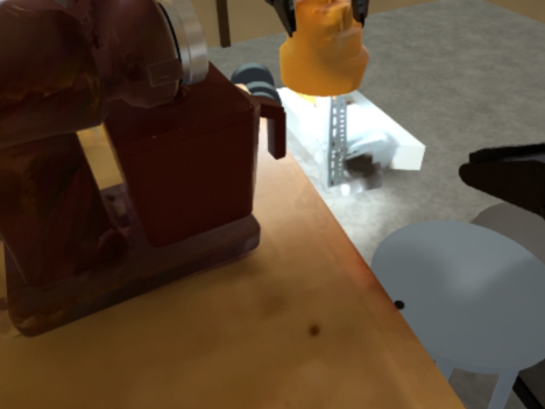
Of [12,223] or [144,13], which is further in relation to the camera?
[12,223]

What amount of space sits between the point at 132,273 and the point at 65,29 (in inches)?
6.93

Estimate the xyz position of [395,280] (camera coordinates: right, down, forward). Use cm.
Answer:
(20.4, 12.6, 75.2)

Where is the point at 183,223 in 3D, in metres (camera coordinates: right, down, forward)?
(-0.070, 0.014, 0.343)

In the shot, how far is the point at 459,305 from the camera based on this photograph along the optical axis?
2.337 feet

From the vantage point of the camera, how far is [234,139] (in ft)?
1.033

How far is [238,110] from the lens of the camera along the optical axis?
306 mm

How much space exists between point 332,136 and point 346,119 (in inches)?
9.55

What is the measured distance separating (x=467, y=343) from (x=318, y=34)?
1.849ft

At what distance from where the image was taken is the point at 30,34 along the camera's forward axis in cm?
23.7

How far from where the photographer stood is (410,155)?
5.294 ft

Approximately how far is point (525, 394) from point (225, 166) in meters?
0.937

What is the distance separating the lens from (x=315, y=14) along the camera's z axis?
260 millimetres

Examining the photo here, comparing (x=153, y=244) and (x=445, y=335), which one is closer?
(x=153, y=244)

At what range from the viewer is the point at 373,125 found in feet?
5.555

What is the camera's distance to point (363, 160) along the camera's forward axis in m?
1.649

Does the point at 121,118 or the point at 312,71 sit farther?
the point at 121,118
